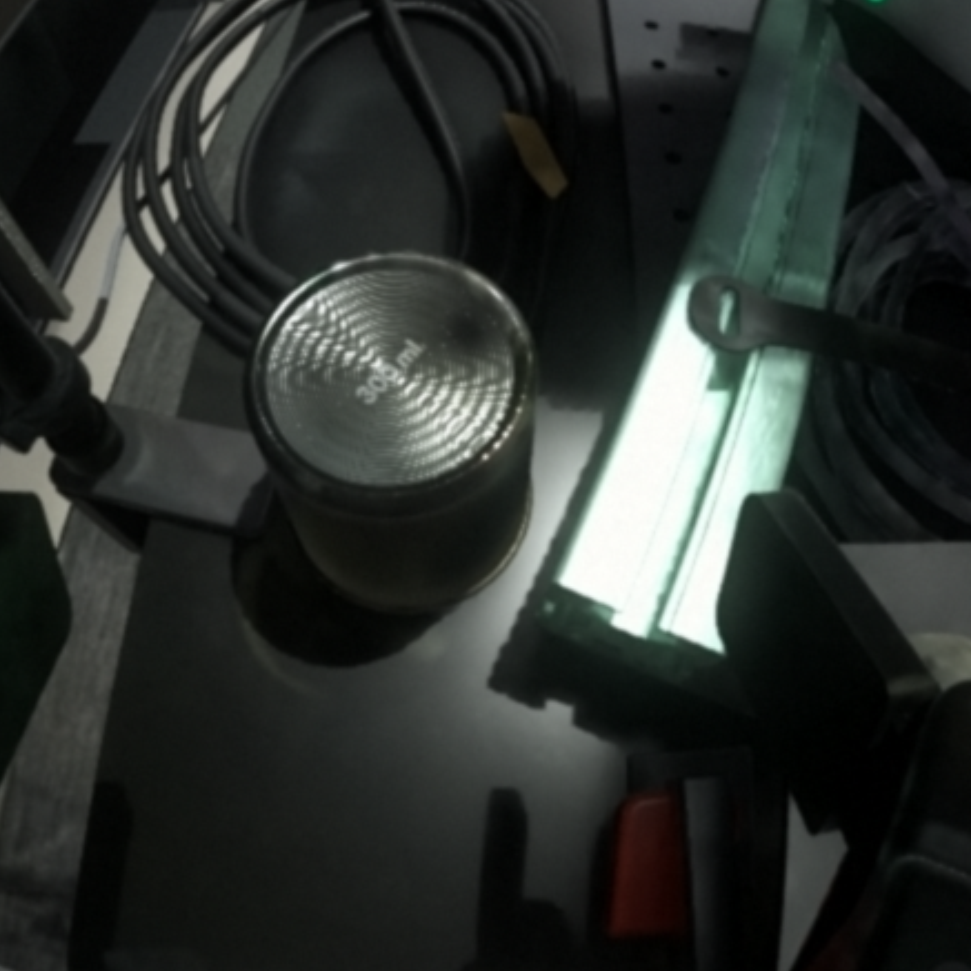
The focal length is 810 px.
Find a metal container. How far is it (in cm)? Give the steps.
Location: (443, 478)
Opposite edges: (251, 431), (534, 431)
Span in pixels = 534 - 251 = 283 px
Actual span ~ 5.4 cm
Distance from the camera = focal length * actual span / span in pixels = 810 * 5.4 / 283 = 15.5 cm
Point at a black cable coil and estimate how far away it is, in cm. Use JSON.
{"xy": [509, 7], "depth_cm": 30.0}
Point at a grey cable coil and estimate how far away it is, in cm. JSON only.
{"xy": [885, 256], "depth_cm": 19.9}
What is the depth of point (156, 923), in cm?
17.1
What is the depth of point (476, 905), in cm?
16.9
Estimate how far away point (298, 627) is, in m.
0.204
